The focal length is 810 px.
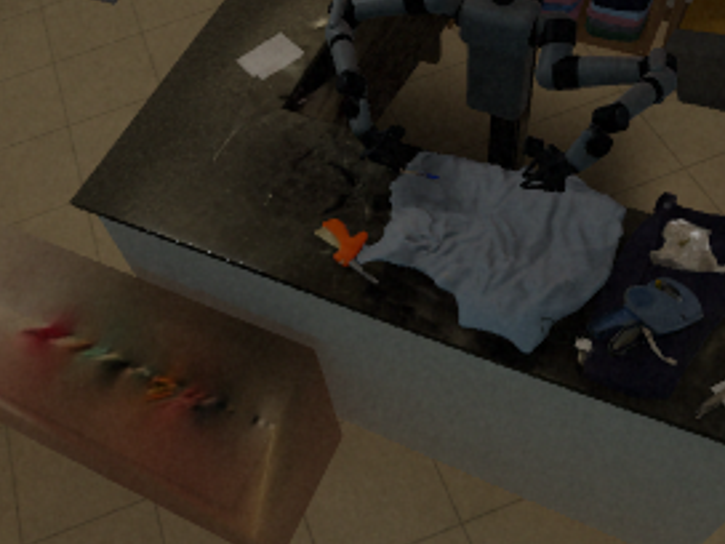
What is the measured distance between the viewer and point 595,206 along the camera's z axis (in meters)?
2.082

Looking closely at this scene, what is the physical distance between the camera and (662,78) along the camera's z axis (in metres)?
1.868

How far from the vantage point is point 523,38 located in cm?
208.7

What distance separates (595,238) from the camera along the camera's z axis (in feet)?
6.660

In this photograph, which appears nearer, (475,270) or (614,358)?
(614,358)

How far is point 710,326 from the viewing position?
6.101ft

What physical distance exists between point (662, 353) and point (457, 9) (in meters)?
1.026

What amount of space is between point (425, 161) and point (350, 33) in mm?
400

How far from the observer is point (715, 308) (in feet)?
6.152

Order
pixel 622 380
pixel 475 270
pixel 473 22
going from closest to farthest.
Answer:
pixel 622 380
pixel 475 270
pixel 473 22

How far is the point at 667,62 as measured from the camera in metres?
1.926

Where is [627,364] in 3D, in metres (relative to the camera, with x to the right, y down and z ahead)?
(0.585, 0.202, 1.823)

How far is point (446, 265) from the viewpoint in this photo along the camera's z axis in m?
1.994

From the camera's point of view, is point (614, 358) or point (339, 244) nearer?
point (614, 358)

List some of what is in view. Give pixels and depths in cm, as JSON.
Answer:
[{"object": "light blue garment", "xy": [467, 252], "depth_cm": 201.4}, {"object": "blue price labeller", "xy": [665, 305], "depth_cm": 184.5}, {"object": "orange tagging gun", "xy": [353, 246], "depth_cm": 207.4}]

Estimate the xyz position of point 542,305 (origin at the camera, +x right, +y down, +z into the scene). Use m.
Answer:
(0.418, 0.077, 1.905)

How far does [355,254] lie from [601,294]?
60.4cm

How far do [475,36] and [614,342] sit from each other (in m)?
0.882
